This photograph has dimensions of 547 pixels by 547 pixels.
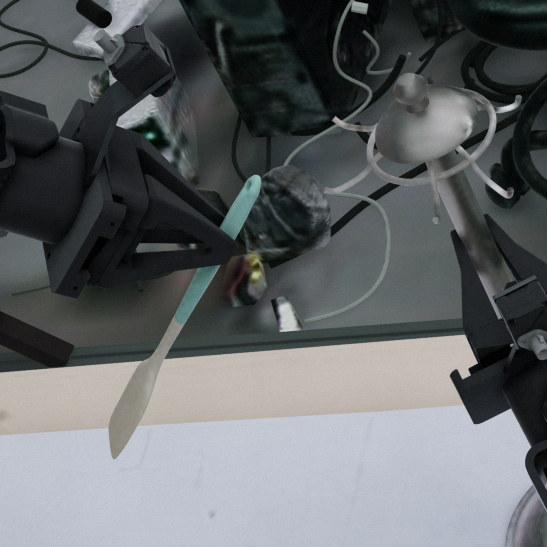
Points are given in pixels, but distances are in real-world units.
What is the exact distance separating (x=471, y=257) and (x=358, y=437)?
0.377 m

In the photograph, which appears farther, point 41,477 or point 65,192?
point 41,477

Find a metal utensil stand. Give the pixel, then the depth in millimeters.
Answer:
(396, 136), 985 millimeters

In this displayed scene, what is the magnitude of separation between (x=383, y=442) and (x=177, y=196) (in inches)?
18.64

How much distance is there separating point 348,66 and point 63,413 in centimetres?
127.4

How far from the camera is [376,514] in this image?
4.431ft

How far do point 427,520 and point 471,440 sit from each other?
0.076 m

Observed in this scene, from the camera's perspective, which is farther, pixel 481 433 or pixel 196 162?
pixel 196 162

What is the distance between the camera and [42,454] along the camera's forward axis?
1.532m

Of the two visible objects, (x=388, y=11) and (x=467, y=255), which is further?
(x=388, y=11)

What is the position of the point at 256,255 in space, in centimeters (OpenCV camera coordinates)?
(-2.4, -2.5, 256.5)

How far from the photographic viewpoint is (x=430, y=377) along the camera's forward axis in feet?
4.760

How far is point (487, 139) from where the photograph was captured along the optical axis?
38.68 inches

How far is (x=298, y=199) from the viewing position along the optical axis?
244.2 cm

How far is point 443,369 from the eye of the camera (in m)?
1.452

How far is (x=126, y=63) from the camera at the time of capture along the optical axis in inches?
36.04

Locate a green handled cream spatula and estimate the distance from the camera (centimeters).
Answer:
(133,402), 107.3 centimeters

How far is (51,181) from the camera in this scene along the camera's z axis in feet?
3.087

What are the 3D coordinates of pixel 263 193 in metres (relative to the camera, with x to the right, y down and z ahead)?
(-0.013, -0.109, 2.454)
